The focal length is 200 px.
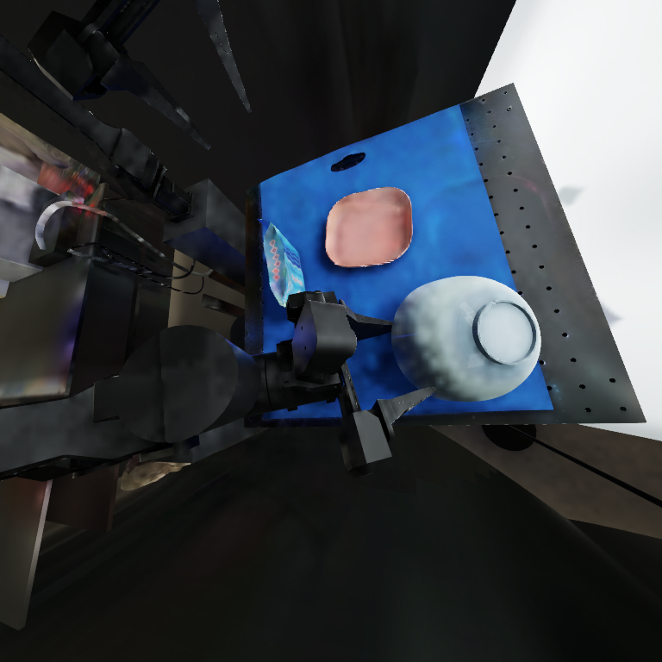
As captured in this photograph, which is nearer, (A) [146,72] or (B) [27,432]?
(B) [27,432]

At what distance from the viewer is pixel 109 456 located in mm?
135

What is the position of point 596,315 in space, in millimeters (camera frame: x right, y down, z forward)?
(311, -19, 232)

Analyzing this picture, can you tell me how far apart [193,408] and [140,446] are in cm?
10.0

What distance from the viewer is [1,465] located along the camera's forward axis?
0.110 meters

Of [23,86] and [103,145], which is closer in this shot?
[23,86]

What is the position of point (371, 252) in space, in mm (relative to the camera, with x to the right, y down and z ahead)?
(66, -129, 325)

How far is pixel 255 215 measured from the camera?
42.2cm

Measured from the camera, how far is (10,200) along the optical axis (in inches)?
24.84

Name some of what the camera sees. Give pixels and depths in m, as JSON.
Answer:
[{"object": "cord", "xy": [40, 224], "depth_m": 0.571}, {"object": "blue packet", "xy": [278, 253], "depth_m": 0.293}, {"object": "bowl", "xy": [456, 317], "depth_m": 0.180}, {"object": "pink dish", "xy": [355, 222], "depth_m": 0.343}]

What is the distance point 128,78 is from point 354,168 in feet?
0.995

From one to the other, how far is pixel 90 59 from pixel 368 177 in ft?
1.080

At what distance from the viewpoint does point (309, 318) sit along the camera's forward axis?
0.147 metres

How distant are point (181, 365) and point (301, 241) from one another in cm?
32.9

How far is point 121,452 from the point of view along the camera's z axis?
5.44 inches

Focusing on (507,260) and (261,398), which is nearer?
(261,398)

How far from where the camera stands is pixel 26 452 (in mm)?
117

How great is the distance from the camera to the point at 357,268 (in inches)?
12.93
